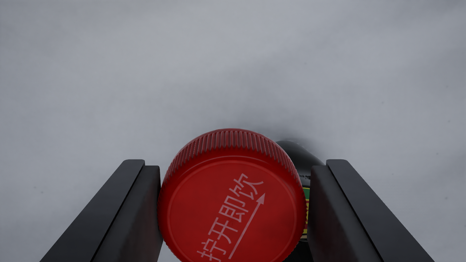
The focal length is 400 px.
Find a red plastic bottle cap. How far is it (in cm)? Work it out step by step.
Position in the image: (226, 193)
Opposite edges: (159, 195), (304, 195)
Size in pixels = 304 - 159 = 145 px
Real size ≈ 2.8 cm
Distance = focal length * real size / size in pixels = 400 * 2.8 / 145 = 7.7 cm
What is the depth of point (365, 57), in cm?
20.5
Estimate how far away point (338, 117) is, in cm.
21.5
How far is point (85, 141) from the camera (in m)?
0.219
